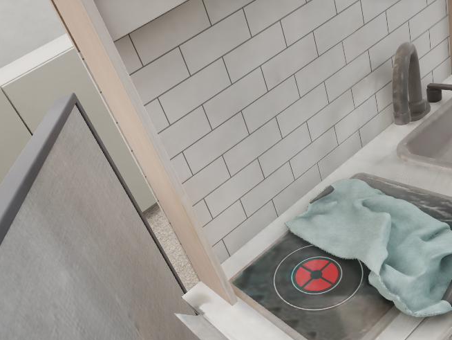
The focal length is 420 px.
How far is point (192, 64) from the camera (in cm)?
47.5
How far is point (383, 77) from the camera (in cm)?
65.5
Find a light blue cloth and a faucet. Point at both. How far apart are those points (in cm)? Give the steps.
Light blue cloth: at (346, 228), depth ≈ 53.8 cm
Faucet: at (400, 84), depth ≈ 56.9 cm
Offset in the image plane ≈ 21.0 cm
Depth offset = 56.9 - 53.8 = 3.1 cm
Straight-line distance = √(offset in the image plane² + depth offset²) = √(21.0² + 3.1²) = 21.2 cm
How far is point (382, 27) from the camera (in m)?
0.62
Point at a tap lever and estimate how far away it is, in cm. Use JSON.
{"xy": [432, 97], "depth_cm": 69.4}
